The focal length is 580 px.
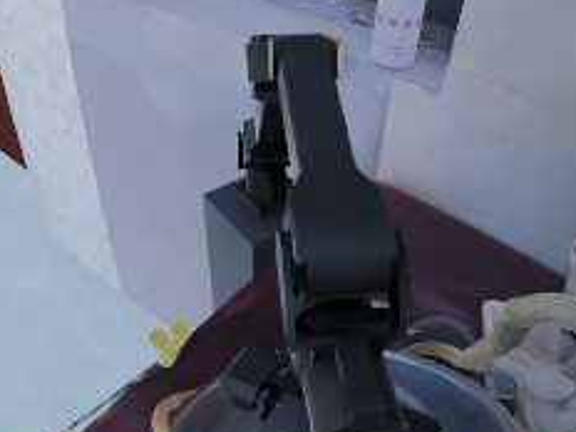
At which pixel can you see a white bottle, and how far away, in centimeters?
(403, 3), 84.4 centimeters

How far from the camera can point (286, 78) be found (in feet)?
1.384

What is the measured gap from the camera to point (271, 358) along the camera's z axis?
1.593ft

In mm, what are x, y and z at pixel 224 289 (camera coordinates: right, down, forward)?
(-111, 128, 1002)

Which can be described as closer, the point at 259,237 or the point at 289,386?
the point at 289,386

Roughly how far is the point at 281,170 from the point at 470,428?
0.444 metres

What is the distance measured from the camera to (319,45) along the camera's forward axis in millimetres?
444

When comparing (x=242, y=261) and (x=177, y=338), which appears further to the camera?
(x=242, y=261)

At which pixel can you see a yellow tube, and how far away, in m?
[175, 341], 0.499 m

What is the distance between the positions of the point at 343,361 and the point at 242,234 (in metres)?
0.528

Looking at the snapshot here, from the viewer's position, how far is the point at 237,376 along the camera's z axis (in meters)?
0.471

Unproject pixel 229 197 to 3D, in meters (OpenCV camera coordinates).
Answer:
(-0.092, -0.030, 0.905)

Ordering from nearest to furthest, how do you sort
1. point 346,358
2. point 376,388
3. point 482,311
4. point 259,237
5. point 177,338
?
point 376,388
point 346,358
point 177,338
point 482,311
point 259,237

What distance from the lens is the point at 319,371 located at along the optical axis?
343 millimetres

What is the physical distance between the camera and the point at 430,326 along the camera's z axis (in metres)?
0.730

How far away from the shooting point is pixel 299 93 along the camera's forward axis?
0.413m

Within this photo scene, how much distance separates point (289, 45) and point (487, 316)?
1.532 ft

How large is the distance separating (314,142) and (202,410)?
1.181 ft

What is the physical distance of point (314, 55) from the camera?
0.438 meters
